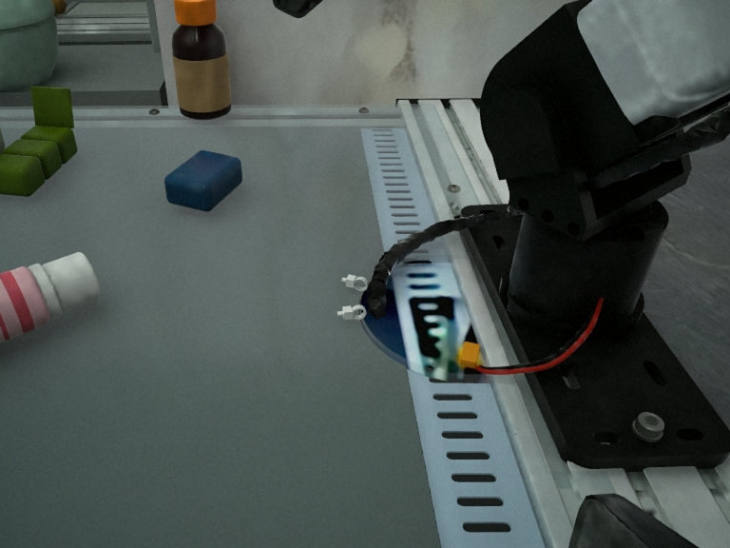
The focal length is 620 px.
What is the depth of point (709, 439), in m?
0.26
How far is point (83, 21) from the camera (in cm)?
77.8
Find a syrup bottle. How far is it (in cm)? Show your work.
Pixel: (212, 82)
Endpoints: (173, 61), (228, 57)
Apparent size = sqrt((228 - 173)**2 + (61 - 57)**2) = 55 px
Physical size ~ 4.6 cm
Depth = focal length * physical size / apparent size = 620 * 4.6 / 55 = 51.9 cm
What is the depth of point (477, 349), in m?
0.31
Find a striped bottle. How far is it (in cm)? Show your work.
Pixel: (16, 293)
Endpoints: (7, 271), (30, 331)
Apparent size = sqrt((30 - 7)**2 + (331 - 271)**2) = 64 px
Physical size ~ 3.2 cm
Depth = focal length * physical size / apparent size = 620 * 3.2 / 64 = 31.0 cm
